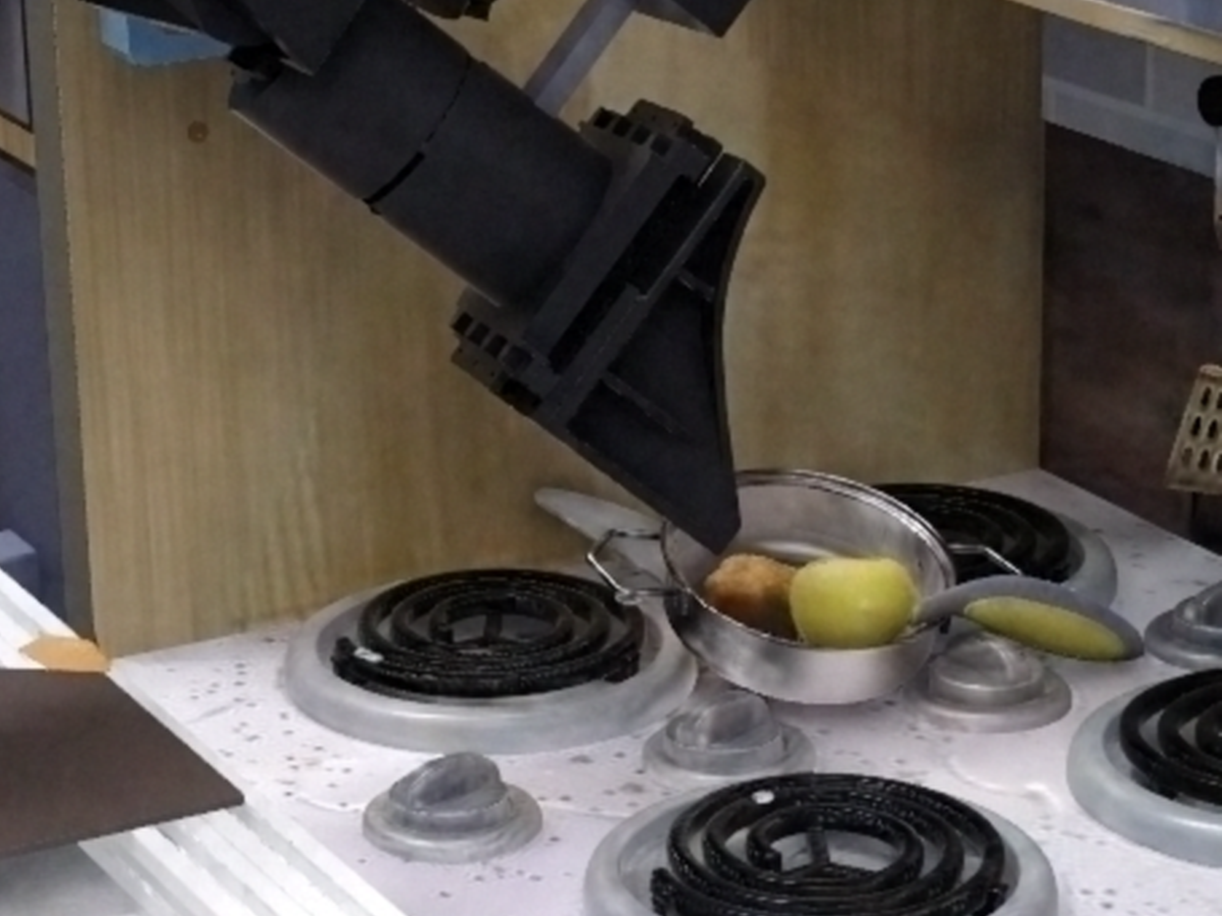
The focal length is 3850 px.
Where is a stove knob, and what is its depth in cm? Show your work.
Location: (973, 662)
Edge pixels: (929, 667), (1044, 667)
Span in the image = 1044 − 929 = 115 px
Real span ≈ 3.6 cm
Depth = focal length × real span ÷ span in the image = 3850 × 3.6 ÷ 115 = 120.5 cm
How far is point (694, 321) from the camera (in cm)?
116.9
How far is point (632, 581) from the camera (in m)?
1.344
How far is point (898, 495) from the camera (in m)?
1.362
